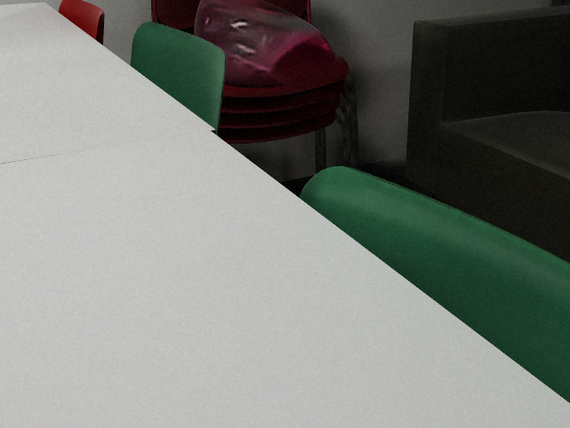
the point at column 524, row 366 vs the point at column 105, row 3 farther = point at column 105, row 3
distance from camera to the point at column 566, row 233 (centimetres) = 159.8
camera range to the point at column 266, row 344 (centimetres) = 41.2
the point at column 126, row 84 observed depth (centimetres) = 107.7
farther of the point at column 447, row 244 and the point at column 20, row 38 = point at column 20, row 38
